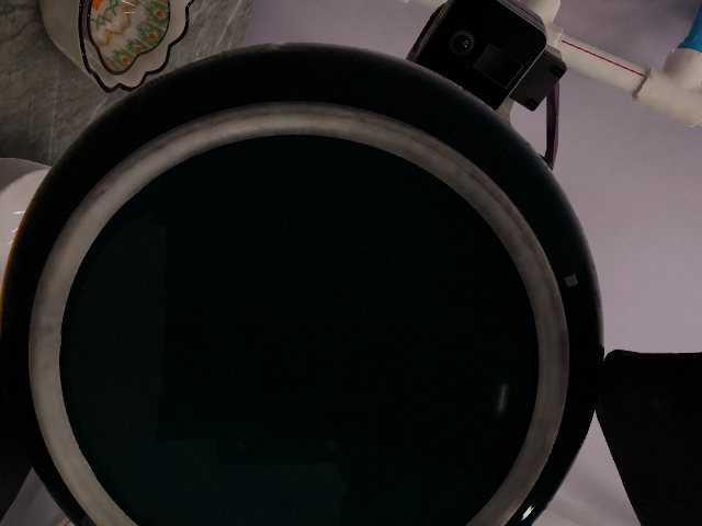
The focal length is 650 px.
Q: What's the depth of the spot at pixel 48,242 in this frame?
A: 3.1in
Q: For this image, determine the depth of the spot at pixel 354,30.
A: 30.0in
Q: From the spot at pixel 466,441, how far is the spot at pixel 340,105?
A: 1.8in
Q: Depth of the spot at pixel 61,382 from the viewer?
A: 3.2in
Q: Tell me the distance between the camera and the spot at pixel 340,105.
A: 2.9in
